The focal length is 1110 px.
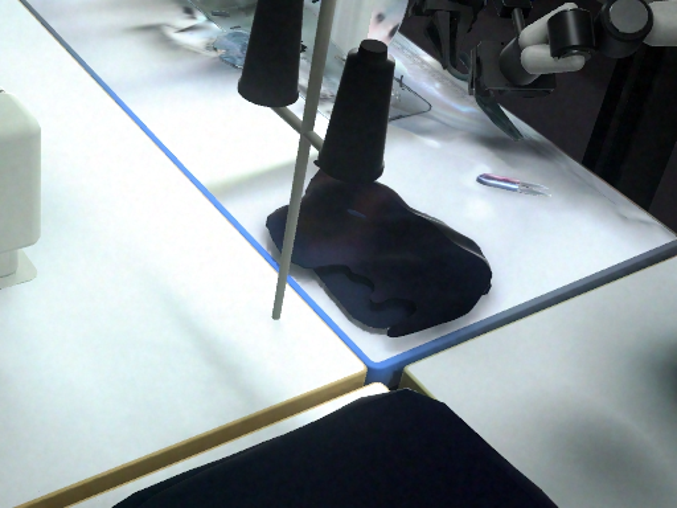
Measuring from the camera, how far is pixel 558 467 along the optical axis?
109.8 centimetres

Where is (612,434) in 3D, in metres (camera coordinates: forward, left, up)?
(1.148, -0.283, -0.186)

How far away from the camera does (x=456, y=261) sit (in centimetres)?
129.1

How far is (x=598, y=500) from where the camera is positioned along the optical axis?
42.18 inches

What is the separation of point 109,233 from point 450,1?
634 mm

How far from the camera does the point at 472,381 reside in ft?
3.86

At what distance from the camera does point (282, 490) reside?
0.88 m

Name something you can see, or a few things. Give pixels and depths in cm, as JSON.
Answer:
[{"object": "dark garment", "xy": [403, 246], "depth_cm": 130.6}, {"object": "thread snips", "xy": [487, 180], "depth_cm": 148.6}]

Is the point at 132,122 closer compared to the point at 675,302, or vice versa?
the point at 675,302

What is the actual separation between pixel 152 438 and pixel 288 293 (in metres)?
0.27

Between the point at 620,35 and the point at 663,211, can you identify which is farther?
the point at 663,211

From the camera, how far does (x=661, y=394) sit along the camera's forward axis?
3.967 ft

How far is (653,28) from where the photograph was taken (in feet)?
4.37

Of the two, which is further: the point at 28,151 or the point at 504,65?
the point at 504,65

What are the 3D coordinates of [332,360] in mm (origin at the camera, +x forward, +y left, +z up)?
(1170, 6, -112)

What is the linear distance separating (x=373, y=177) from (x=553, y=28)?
1.556ft

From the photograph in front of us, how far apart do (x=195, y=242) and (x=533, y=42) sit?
1.618 ft

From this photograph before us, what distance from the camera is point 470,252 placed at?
1.31m
